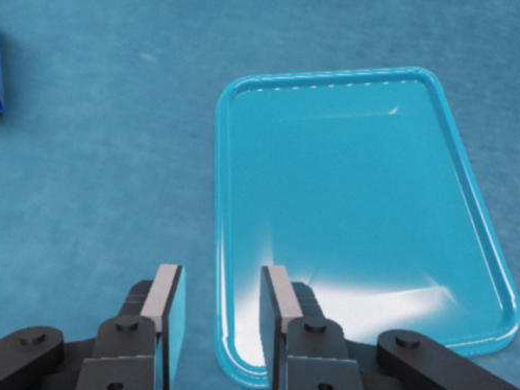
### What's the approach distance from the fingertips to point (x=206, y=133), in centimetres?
About 10.1 centimetres.

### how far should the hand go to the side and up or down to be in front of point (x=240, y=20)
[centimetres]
0.9 centimetres to the right, 9.3 centimetres up.

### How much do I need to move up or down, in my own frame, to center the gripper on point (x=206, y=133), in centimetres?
3.9 centimetres up.

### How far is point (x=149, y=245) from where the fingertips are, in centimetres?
About 7.0 centimetres.

